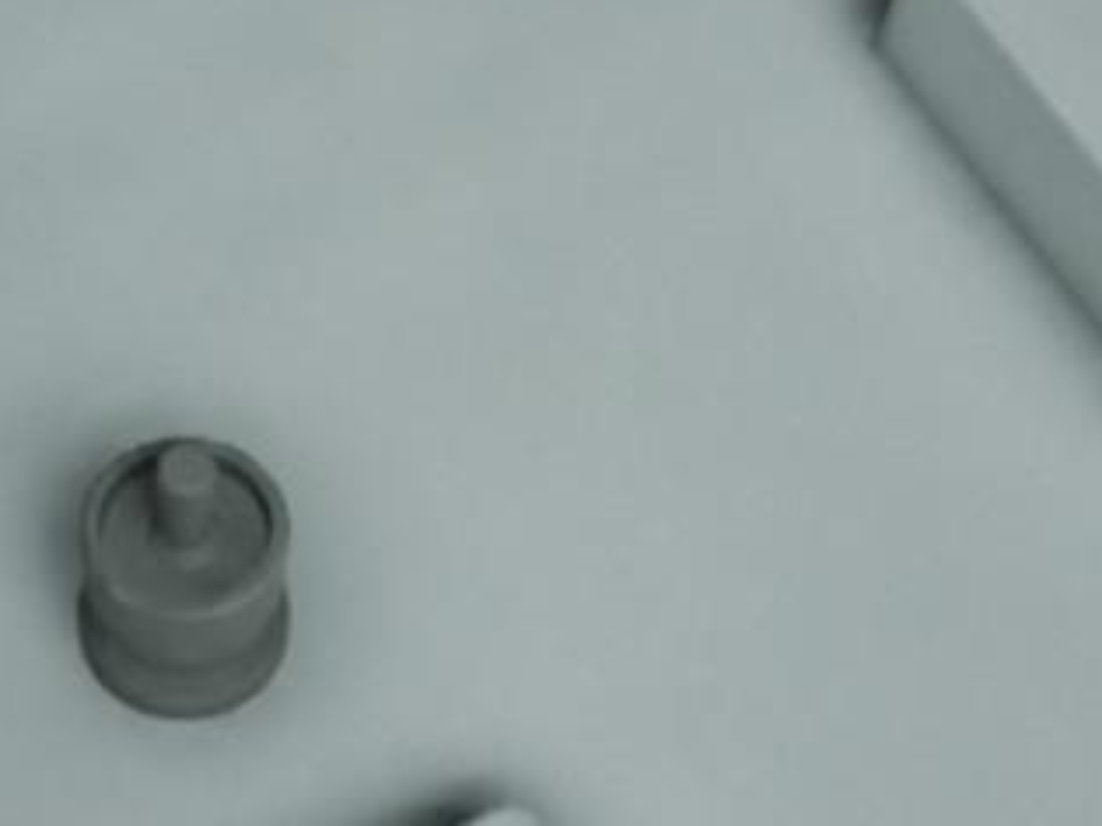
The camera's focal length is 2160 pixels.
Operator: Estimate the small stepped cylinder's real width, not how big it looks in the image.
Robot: 13 millimetres
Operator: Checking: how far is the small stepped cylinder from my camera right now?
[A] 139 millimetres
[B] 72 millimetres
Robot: [A] 139 millimetres
